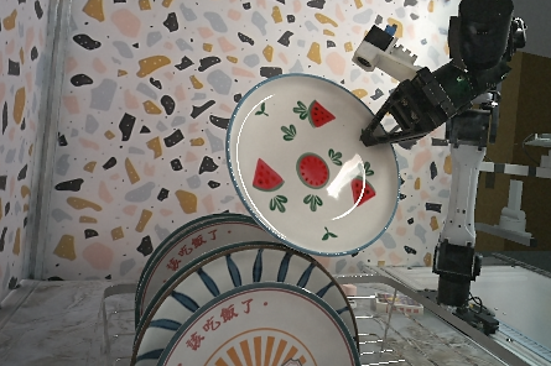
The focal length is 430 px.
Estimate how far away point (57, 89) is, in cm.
85.7
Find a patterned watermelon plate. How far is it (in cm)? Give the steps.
Position in the image: (285, 162)
Edge pixels: (244, 96), (382, 234)
Span in the image = sqrt((382 - 244)**2 + (234 - 96)**2) = 195 px
True span ~ 20.7 cm
Depth = focal length * true span / span in the image = 430 * 20.7 / 195 = 45.6 cm
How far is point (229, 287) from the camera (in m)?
0.393
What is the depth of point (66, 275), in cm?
89.8
